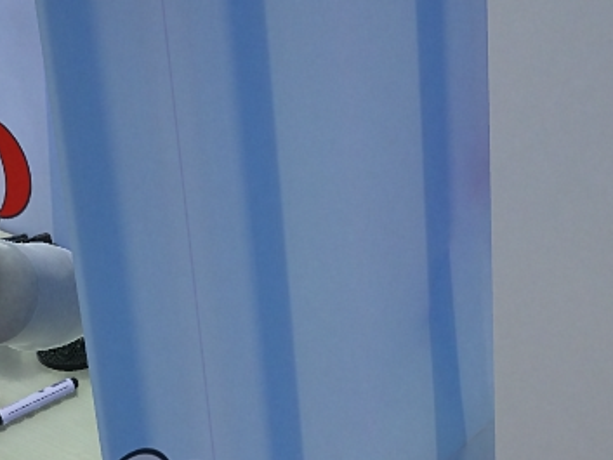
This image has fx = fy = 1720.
How far back from the lens is point column 4, row 308? Use meters. ~1.39 metres
Tell me the distance between point column 4, row 308 and point column 65, row 266. Use meters. ~0.10 metres
Is point column 32, row 410 further away from the camera than point column 65, row 266? yes
Compute the depth of point column 37, row 348 in camera coordinates. Use meters. ~1.48 metres
